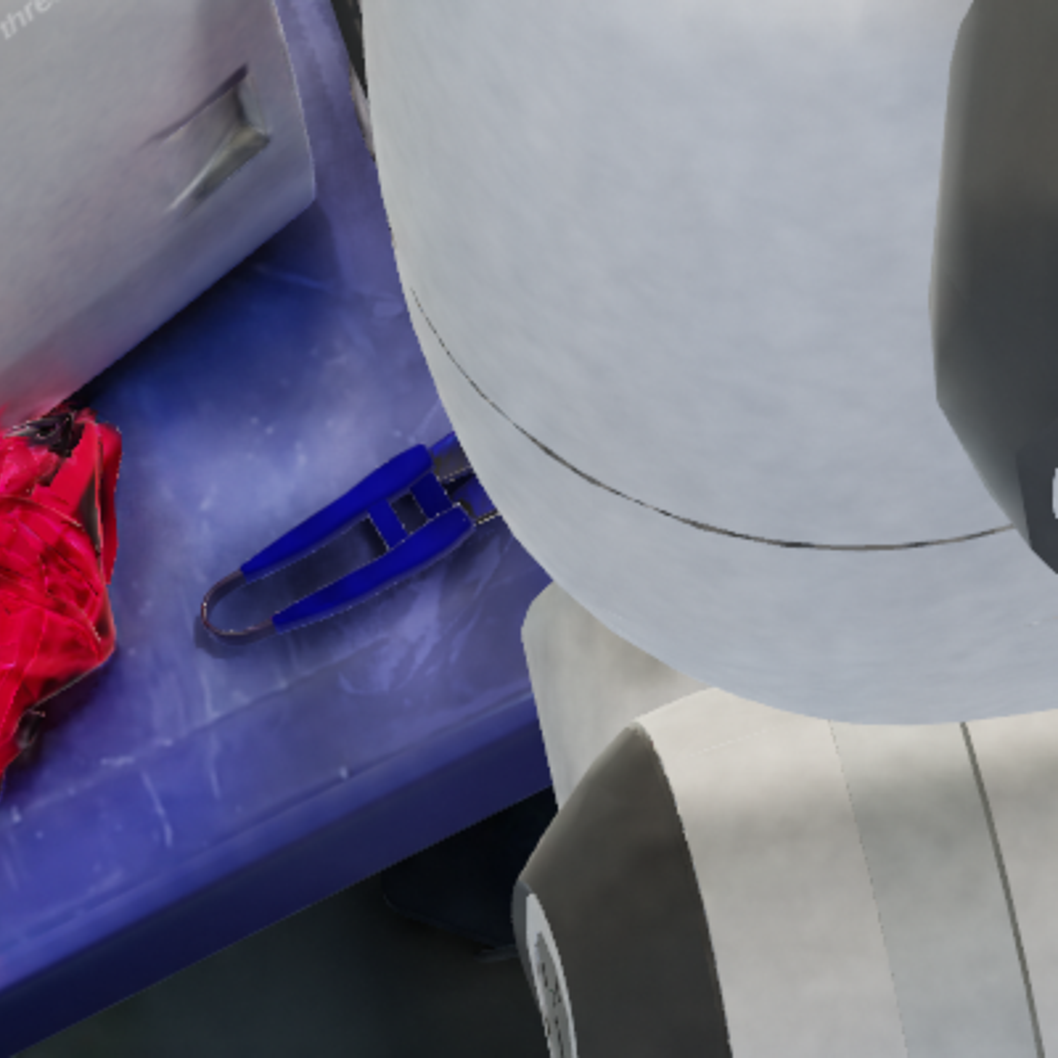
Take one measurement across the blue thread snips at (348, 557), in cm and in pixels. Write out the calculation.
Actual size ≈ 2.2 cm
Edge pixels: (317, 511), (373, 594)
Apparent size = √((373 − 317)² + (594 − 511)²) = 100 px
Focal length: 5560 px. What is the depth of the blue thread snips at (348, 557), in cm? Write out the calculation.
Depth = focal length × actual size / apparent size = 5560 × 2.2 / 100 = 122.3 cm
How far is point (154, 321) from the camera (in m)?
1.184
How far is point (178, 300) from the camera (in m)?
1.184
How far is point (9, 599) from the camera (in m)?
1.148
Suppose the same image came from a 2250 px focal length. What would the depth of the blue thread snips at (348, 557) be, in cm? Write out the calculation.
Depth = focal length × actual size / apparent size = 2250 × 2.2 / 100 = 49.5 cm
